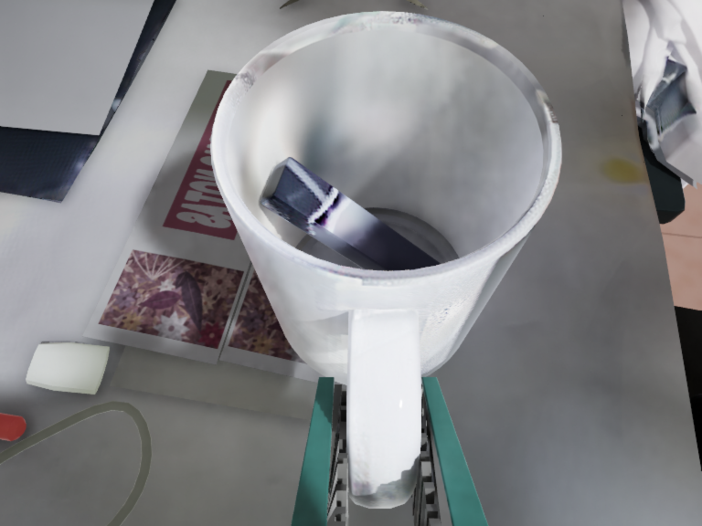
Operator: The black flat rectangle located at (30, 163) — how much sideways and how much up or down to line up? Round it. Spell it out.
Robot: twenty-two centimetres left, two centimetres up
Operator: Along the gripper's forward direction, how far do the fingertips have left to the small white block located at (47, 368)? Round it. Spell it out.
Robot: ten centimetres
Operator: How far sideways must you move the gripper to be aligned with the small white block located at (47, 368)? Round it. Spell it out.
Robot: seventeen centimetres left
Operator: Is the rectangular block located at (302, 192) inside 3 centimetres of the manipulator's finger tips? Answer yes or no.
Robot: no
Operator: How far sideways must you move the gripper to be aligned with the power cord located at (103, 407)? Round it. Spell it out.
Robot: fourteen centimetres left
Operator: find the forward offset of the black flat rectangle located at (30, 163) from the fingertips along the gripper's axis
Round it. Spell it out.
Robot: twenty-one centimetres
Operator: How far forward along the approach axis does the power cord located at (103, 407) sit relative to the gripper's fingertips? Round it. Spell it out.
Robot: nine centimetres
